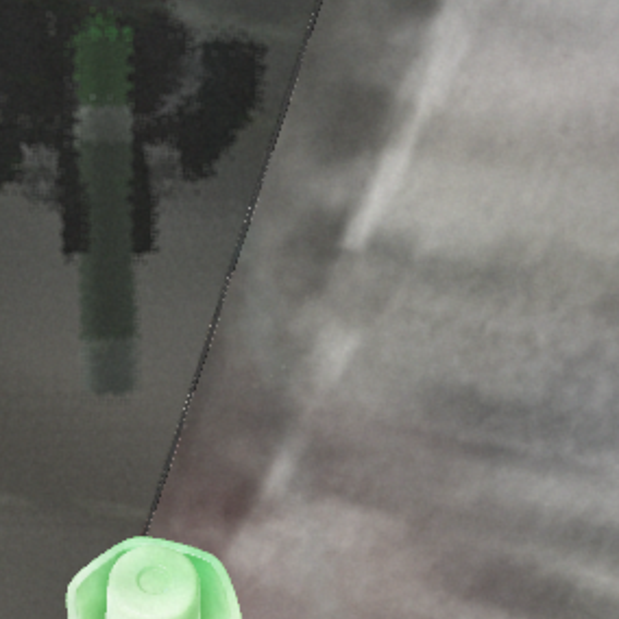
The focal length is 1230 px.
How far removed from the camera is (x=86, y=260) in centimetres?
26.7

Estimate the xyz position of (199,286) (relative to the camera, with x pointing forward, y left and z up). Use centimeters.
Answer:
(27.4, 2.5, 0.5)

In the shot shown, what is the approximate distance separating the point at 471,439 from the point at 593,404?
31 millimetres

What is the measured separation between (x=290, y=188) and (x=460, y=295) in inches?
1.94

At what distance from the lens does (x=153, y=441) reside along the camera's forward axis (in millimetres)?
289

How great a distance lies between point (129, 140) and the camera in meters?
0.257

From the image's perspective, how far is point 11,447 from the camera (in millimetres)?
284

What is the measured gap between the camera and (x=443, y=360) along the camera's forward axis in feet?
0.985

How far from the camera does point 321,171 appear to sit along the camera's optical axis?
274 millimetres

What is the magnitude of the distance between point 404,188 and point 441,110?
0.019 m

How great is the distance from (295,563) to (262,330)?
2.64 inches

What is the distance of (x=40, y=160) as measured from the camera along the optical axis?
0.838 ft

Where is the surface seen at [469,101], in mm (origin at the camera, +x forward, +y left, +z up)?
(273, -35, 45)

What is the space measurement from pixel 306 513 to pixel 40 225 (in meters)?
0.103

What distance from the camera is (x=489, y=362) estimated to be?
0.303 m

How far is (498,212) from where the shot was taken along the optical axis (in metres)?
0.286

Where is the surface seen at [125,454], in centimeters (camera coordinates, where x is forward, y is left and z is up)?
(28.9, 4.3, -3.4)

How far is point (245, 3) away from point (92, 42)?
32 mm
